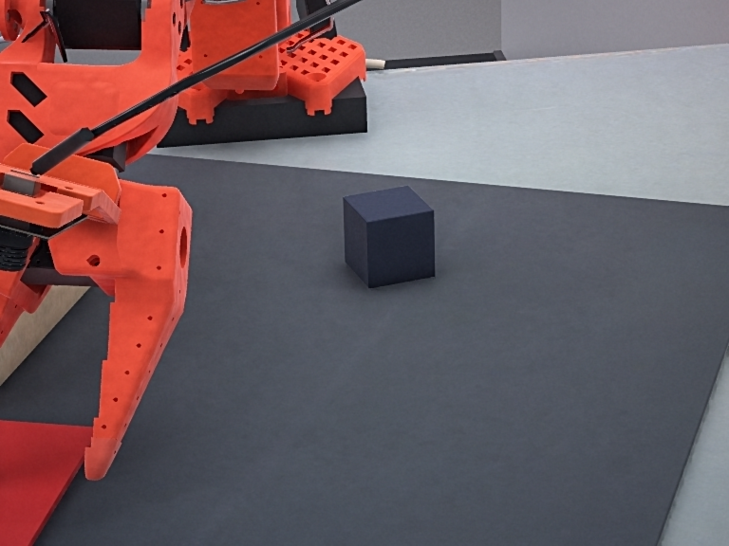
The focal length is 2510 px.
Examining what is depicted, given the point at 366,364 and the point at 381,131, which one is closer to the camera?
the point at 366,364

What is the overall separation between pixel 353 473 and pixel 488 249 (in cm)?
19.6

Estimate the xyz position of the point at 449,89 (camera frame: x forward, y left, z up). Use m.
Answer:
(1.236, -0.042, 0.090)

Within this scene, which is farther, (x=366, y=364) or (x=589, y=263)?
(x=589, y=263)

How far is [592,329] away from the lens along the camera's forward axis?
3.228 feet

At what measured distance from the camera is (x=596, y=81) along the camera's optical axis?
1.24 m

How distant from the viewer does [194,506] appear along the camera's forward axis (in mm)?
867

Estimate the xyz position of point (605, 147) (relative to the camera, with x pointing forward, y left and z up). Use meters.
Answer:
(1.162, -0.111, 0.058)

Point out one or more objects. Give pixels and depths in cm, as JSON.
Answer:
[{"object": "dark cube", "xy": [379, 231], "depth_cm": 101.3}]

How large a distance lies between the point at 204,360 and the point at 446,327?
9.7 cm

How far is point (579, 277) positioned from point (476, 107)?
205 mm

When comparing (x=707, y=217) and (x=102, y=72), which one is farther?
(x=707, y=217)

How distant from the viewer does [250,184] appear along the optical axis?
1126 mm

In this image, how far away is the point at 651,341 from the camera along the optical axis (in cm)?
97.3

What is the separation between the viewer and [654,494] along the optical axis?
0.87 meters

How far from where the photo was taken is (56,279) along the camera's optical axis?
876mm

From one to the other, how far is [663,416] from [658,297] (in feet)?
0.33

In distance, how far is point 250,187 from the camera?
1.12m
